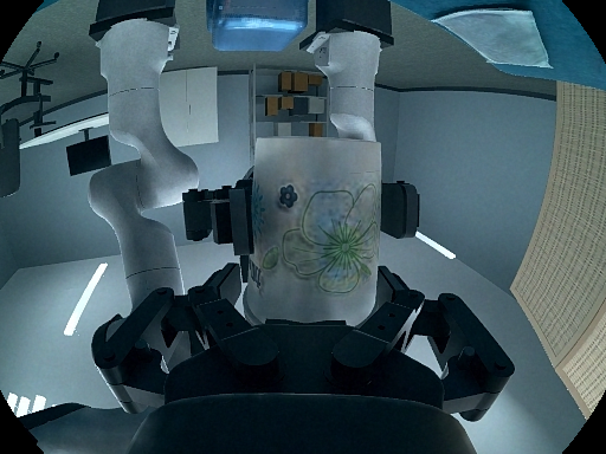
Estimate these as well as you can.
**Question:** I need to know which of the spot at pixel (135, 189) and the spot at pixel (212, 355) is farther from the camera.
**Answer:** the spot at pixel (135, 189)

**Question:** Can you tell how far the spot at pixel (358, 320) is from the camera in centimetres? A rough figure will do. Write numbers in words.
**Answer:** ten centimetres

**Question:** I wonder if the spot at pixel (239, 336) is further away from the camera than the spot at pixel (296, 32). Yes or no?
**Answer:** no

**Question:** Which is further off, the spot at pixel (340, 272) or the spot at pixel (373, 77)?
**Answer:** the spot at pixel (373, 77)

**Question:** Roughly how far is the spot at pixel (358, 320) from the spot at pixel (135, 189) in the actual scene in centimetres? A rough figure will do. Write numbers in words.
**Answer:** forty-five centimetres

